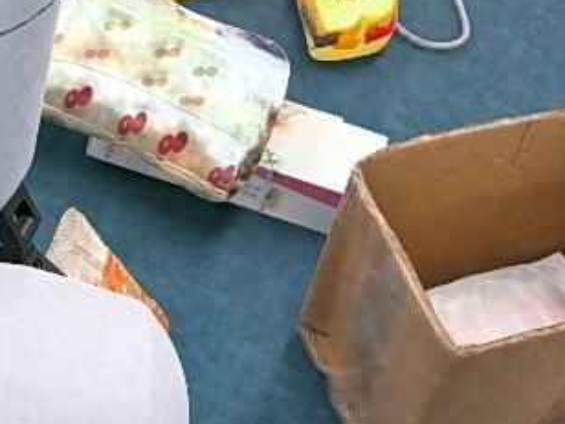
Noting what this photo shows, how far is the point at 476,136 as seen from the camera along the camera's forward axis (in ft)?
3.675

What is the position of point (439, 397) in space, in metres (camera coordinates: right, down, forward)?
(0.086, 0.102, 1.044)

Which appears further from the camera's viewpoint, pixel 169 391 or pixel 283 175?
pixel 283 175

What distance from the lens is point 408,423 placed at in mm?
1072

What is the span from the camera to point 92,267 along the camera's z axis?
1.077 metres

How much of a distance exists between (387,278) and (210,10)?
0.331 meters

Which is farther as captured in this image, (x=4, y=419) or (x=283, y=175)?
(x=283, y=175)

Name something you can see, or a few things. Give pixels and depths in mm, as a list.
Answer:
- yellow tape measure (347, 0): 1309 mm

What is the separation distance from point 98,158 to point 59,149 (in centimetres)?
2.5

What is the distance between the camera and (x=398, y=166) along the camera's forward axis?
43.44 inches

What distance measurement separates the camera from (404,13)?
1.365 meters

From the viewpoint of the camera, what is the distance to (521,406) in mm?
1105

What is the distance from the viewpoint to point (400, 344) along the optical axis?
1062mm

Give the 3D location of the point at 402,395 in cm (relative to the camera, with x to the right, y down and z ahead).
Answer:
(6.8, 10.4, 107.1)

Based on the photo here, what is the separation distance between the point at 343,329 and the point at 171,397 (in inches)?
17.53

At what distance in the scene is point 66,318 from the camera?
2.193 ft

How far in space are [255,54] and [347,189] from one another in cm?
18.1
